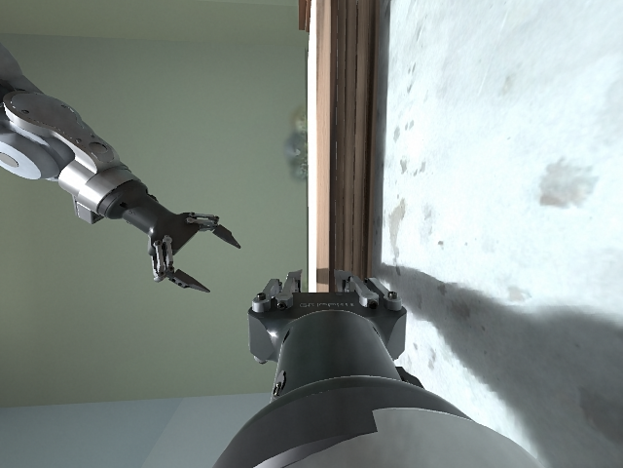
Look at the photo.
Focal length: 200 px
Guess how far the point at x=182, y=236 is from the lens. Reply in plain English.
The point at x=182, y=236 appears at a camera distance of 0.329m.

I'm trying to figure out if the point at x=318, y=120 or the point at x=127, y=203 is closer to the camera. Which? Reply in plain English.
Of the two, the point at x=318, y=120 and the point at x=127, y=203, the one nearest the camera is the point at x=318, y=120.

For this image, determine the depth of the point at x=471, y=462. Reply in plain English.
From the viewpoint of this photo, the point at x=471, y=462 is 0.028m away.

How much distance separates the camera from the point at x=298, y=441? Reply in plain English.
The point at x=298, y=441 appears at a camera distance of 0.032m.

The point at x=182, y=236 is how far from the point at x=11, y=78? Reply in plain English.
The straight-line distance between the point at x=11, y=78 and the point at x=182, y=236 is 0.260m.

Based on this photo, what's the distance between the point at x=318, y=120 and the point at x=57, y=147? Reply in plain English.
Between the point at x=318, y=120 and the point at x=57, y=147, the distance is 0.330m.

